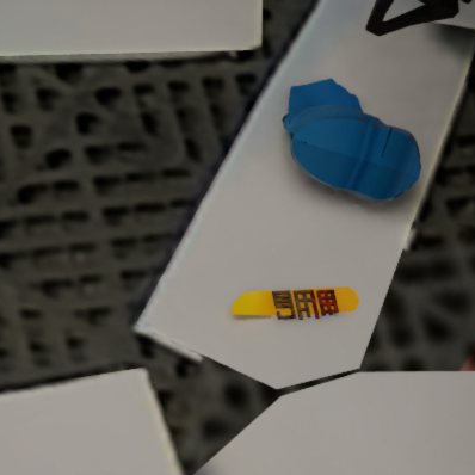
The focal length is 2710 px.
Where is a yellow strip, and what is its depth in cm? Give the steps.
Location: (310, 303)
Edges: (232, 307), (359, 301)
Apparent span = sqrt((359 - 232)^2 + (307 - 301)^2) = 127 px
True span: about 11.1 cm
Depth = focal length * true span / apparent span = 2710 * 11.1 / 127 = 236.9 cm
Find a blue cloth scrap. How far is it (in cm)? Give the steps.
Location: (350, 141)
Edges: (288, 105), (409, 188)
Apparent span = sqrt((409 - 288)^2 + (188 - 105)^2) = 147 px
True span: about 13.1 cm
Depth = focal length * true span / apparent span = 2710 * 13.1 / 147 = 241.5 cm
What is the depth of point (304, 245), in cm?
231.9
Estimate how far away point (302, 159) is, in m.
2.31
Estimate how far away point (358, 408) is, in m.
2.25
